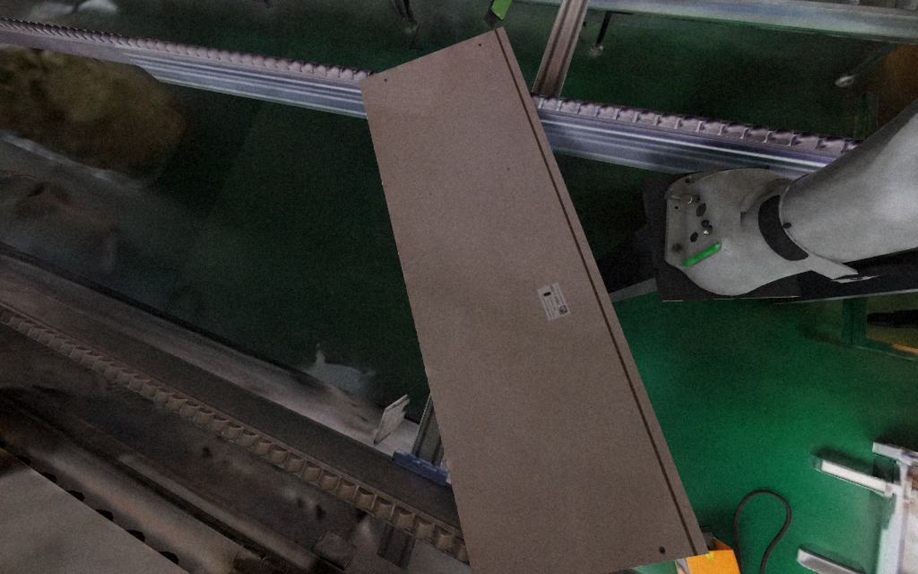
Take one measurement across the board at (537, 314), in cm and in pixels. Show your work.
Actual span ≈ 35.1 cm
Edge pixels: (423, 360), (605, 288)
Apparent span = √((605 − 423)² + (360 − 288)²) = 196 px
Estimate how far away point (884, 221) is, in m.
0.243
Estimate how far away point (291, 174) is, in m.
1.774
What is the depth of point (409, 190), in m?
0.553
